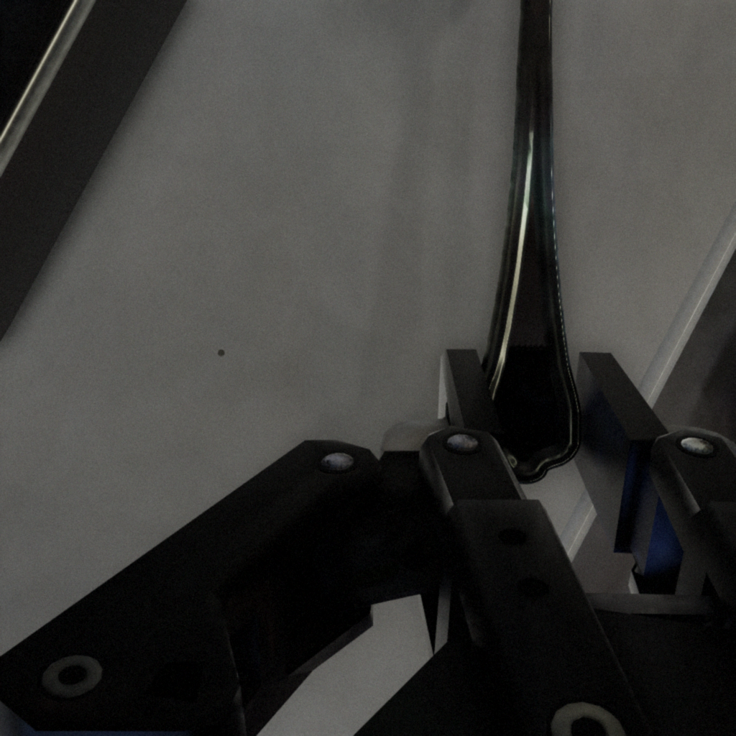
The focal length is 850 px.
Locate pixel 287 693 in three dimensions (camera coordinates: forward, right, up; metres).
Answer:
(0.113, -0.011, -0.043)

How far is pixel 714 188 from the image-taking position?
0.631 feet

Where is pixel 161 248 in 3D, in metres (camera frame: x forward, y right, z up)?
(0.195, -0.047, 0.027)

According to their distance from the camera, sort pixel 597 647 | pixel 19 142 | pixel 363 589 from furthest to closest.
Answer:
pixel 19 142, pixel 363 589, pixel 597 647

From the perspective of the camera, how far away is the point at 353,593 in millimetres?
119

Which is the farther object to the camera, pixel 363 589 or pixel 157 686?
pixel 363 589

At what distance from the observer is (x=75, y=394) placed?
195 mm

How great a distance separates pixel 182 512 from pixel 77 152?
0.082 m

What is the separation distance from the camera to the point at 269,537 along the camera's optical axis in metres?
0.101

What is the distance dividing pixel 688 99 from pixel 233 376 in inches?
4.75

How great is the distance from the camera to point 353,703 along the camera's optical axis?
0.632ft

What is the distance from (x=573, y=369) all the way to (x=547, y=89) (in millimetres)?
62

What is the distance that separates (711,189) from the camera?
7.57 inches

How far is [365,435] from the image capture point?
19.3 cm

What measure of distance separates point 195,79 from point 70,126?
0.036 meters

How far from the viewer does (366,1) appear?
0.639 feet

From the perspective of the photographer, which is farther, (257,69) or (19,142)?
(257,69)
